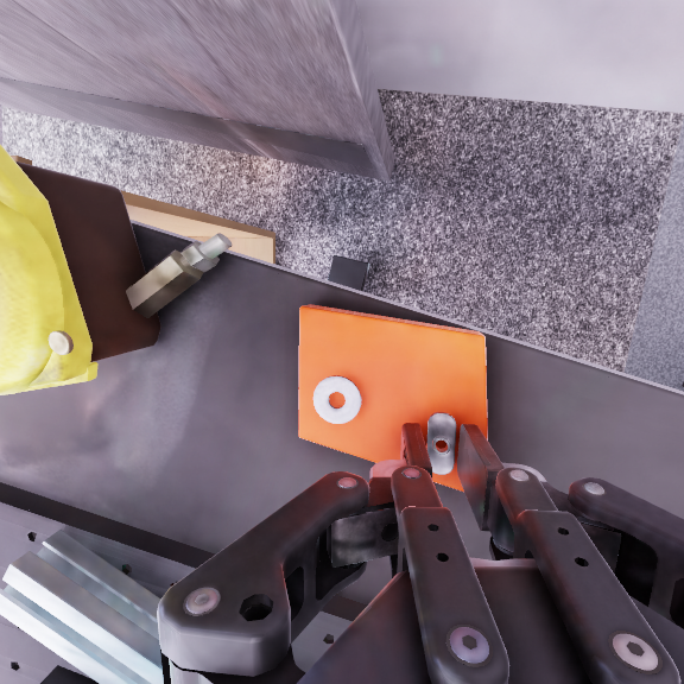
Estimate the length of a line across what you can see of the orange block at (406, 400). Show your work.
Real size ~ 7.5 cm
Endpoints: (299, 383), (486, 413)
Apparent size = sqrt((486 - 299)**2 + (413 - 383)**2) = 189 px
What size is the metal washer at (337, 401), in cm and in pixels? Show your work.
Real size ~ 2.0 cm
Endpoints: (337, 375), (337, 423)
Apparent size = 423 - 375 = 48 px
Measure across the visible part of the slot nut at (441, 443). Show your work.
Real size ~ 2.5 cm
Endpoints: (441, 412), (441, 474)
Apparent size = 474 - 412 = 62 px
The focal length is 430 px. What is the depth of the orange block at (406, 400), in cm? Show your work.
Depth = focal length * real size / apparent size = 430 * 7.5 / 189 = 17.1 cm
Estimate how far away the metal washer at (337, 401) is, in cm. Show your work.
Depth = focal length * real size / apparent size = 430 * 2.0 / 48 = 17.9 cm
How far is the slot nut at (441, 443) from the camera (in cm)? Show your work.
Depth = focal length * real size / apparent size = 430 * 2.5 / 62 = 17.3 cm
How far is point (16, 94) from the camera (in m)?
0.867
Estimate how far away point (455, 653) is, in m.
0.063
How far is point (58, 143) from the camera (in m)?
1.038
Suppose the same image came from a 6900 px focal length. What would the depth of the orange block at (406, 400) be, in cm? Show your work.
Depth = focal length * real size / apparent size = 6900 * 7.5 / 189 = 273.8 cm
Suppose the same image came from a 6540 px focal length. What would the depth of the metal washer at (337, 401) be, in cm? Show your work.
Depth = focal length * real size / apparent size = 6540 * 2.0 / 48 = 272.5 cm
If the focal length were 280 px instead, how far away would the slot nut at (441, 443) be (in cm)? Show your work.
Depth = focal length * real size / apparent size = 280 * 2.5 / 62 = 11.3 cm
